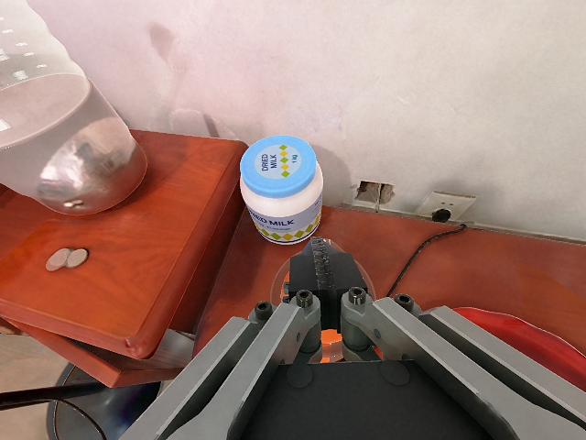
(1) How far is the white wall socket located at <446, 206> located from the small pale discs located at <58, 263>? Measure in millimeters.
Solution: They're about 680 millimeters apart.
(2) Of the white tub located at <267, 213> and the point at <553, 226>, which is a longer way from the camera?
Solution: Looks like the point at <553, 226>.
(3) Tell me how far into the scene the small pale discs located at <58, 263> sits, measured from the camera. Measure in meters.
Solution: 0.295 meters, roughly.
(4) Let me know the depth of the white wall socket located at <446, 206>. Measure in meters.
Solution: That's 0.496 meters.
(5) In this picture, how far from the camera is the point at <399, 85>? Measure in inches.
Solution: About 12.9 inches.
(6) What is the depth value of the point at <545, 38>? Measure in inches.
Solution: It's roughly 10.0 inches from the lens.
